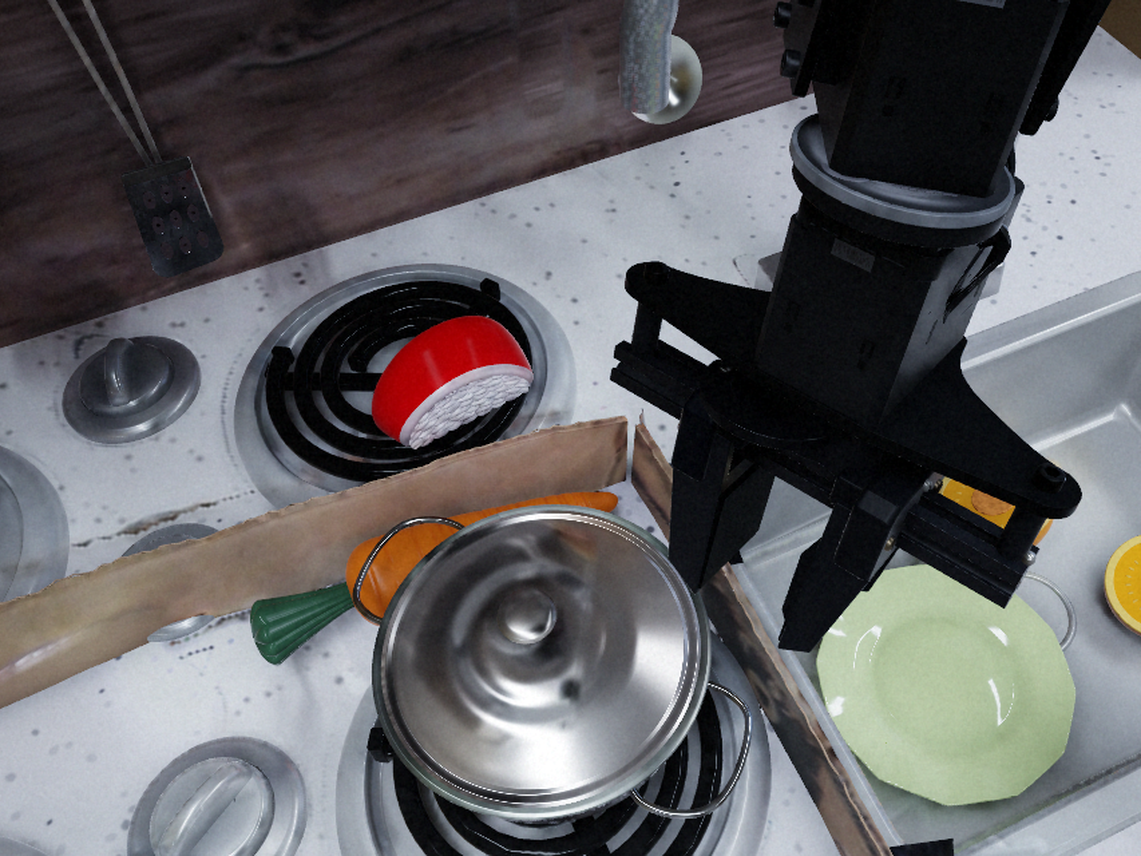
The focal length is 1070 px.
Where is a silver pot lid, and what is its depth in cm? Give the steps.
Location: (502, 713)
Opposite edges: (381, 658), (699, 658)
Apparent size = 699 - 381 = 318 px
Physical size ≈ 8.7 cm
Distance from the camera = focal length × physical size / apparent size = 1070 × 8.7 / 318 = 29.3 cm
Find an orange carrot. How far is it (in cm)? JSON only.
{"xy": [277, 615], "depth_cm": 32.9}
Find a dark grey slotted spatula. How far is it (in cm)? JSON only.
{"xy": [139, 181], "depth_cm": 38.5}
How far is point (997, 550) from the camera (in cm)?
20.9
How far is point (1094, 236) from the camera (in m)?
0.456
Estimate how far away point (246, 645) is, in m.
0.353
